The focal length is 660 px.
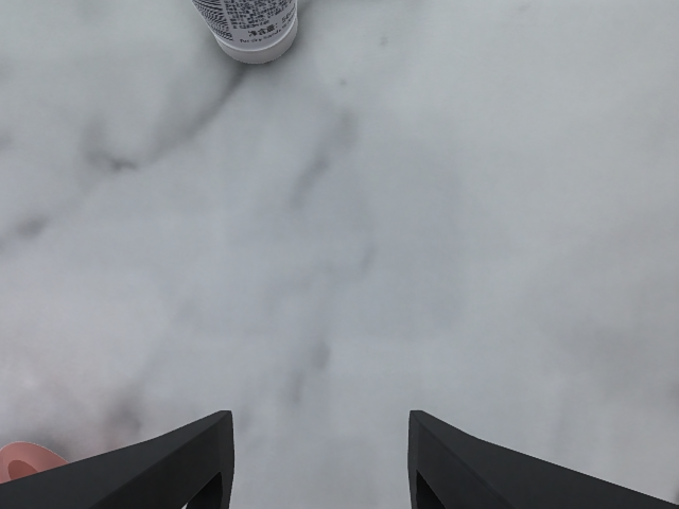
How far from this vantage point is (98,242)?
0.824 feet

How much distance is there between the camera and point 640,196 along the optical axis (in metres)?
0.25

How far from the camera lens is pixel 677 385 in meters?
0.24

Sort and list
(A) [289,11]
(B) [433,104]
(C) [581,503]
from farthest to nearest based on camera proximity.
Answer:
(B) [433,104] → (A) [289,11] → (C) [581,503]

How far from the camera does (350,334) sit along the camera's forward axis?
0.797 feet

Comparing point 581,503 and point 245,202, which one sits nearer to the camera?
point 581,503

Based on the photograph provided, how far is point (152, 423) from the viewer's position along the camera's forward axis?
0.791 feet

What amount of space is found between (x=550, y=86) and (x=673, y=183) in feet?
0.19

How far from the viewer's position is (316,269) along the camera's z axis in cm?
24.7

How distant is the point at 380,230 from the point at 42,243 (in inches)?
5.07

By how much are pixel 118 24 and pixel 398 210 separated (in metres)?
0.13

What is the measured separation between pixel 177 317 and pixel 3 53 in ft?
0.42

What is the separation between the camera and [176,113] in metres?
0.26

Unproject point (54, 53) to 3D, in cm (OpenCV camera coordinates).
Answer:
(-11.3, -8.0, 26.2)

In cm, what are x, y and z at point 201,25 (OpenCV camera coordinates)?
(-5.5, -9.1, 26.2)

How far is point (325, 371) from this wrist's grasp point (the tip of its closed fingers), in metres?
0.10

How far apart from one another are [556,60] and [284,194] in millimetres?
117

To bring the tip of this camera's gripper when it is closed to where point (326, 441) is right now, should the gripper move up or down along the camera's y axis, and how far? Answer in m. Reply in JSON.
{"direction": "down", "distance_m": 0.028}

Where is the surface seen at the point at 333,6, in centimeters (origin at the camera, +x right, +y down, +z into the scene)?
(-0.2, -9.8, 26.1)

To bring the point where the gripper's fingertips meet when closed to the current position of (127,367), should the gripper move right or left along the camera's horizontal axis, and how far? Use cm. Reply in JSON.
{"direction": "left", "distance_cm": 7.4}

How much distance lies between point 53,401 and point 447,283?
152mm

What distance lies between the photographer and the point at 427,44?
0.26 m

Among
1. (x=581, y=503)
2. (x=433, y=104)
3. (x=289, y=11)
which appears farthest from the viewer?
(x=433, y=104)

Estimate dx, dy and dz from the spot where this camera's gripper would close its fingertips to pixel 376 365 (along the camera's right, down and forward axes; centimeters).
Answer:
(1.7, 0.1, 9.7)

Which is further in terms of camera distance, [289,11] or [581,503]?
[289,11]

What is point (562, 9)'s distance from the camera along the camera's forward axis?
0.26 m

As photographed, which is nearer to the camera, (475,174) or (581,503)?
(581,503)
